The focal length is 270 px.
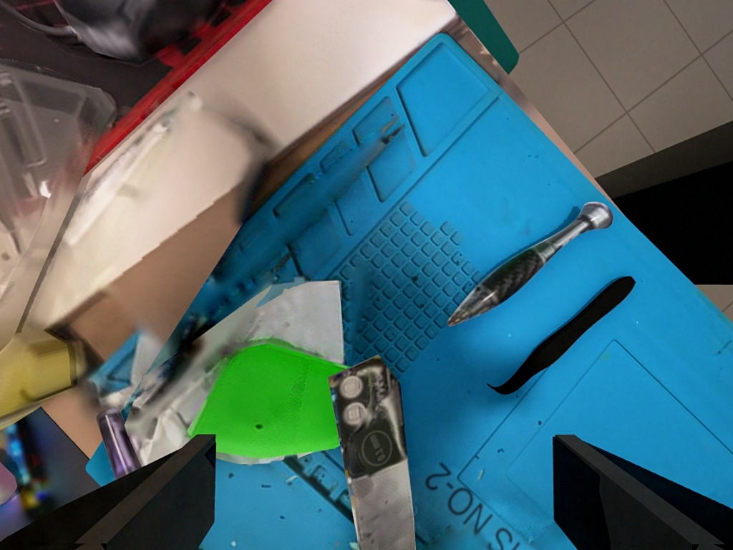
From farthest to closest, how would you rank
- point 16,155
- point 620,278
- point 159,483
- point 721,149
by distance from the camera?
point 721,149
point 620,278
point 16,155
point 159,483

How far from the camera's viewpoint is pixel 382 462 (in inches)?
5.47

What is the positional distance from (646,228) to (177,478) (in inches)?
20.61

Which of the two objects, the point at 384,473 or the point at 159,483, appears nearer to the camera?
the point at 159,483

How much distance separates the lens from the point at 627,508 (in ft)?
0.203

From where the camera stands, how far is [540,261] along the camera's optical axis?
0.457ft

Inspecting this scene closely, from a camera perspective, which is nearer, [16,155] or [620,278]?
[16,155]

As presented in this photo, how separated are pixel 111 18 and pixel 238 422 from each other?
0.192 metres

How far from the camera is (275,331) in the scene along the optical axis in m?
0.139

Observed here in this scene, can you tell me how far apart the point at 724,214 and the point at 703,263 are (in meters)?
0.073

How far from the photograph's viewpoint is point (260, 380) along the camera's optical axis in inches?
5.24

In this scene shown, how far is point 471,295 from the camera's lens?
0.144 meters

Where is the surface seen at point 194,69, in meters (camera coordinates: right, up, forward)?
(-0.088, 0.106, 0.140)

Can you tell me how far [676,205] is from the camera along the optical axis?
1.044 ft

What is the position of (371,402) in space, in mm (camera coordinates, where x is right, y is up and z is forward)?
(3, -65, 139)

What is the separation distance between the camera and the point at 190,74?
14.1cm

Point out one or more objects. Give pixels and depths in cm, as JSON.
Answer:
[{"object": "green plastic scraper", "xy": [244, 398], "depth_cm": 13.2}, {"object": "purple rod", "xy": [114, 429], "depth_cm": 12.8}, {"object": "black curved tweezers", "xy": [575, 328], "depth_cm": 15.1}, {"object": "metal pry blade", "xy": [357, 389], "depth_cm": 13.7}]
